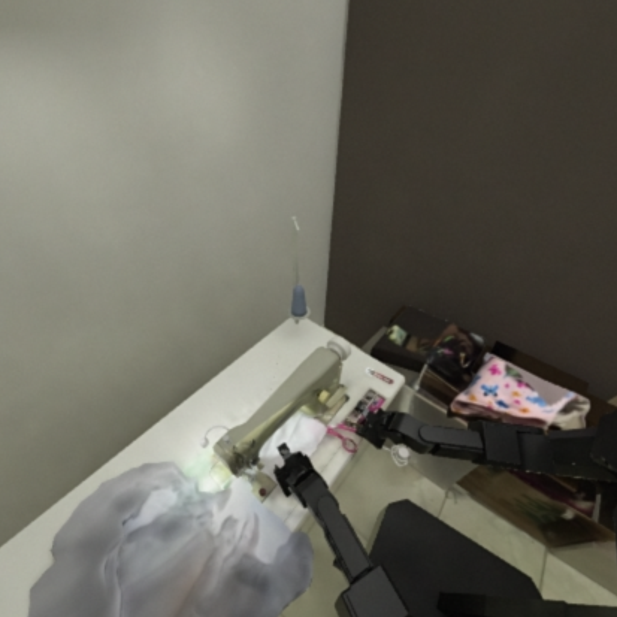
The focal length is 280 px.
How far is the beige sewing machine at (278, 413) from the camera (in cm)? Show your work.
Physical size ≈ 50.7 cm
Opposite edges: (219, 485), (330, 351)
Size in the image = √((330 - 219)² + (485 - 351)²) = 174 px
Distance from the camera = focal length × physical size / size in the image = 280 × 50.7 / 174 = 81.6 cm
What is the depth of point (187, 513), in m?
0.728
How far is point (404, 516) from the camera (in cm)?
118.4
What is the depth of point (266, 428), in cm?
69.4
